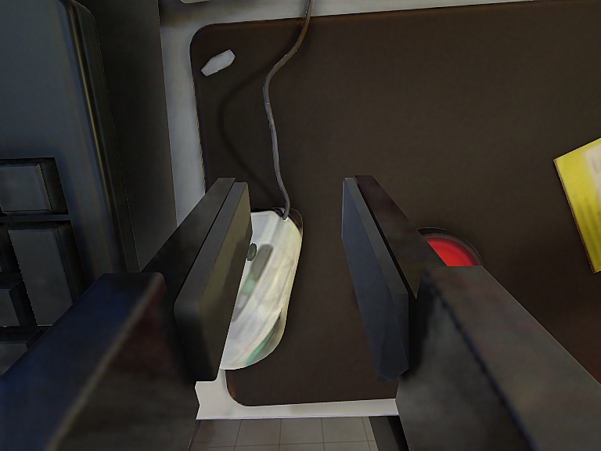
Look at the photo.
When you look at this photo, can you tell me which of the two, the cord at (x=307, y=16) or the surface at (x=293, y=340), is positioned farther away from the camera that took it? The surface at (x=293, y=340).
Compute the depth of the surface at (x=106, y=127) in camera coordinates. 3.6 inches.
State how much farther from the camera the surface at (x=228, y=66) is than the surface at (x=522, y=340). 7.2 inches.
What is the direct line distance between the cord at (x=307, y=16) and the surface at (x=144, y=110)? 4.6 inches.
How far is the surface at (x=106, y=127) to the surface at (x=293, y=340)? 7.6 inches.
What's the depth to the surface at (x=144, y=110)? 6.9 inches.
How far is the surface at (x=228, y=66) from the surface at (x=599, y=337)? 13.2 inches.
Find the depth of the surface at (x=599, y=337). 9.3 inches.
